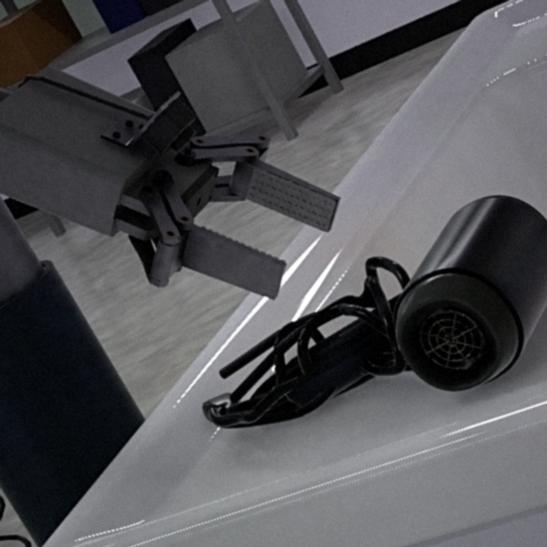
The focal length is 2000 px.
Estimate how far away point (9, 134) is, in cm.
114.4
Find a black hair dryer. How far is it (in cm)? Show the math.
Position in the image: (496, 313)
Endpoints: (426, 254), (531, 334)
Apparent size = sqrt((531 - 426)^2 + (334 - 254)^2) = 132 px
Physical size ≈ 7.4 cm
Depth = focal length * physical size / apparent size = 2000 * 7.4 / 132 = 112.1 cm
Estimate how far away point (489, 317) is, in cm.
105.6
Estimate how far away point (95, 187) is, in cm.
113.9
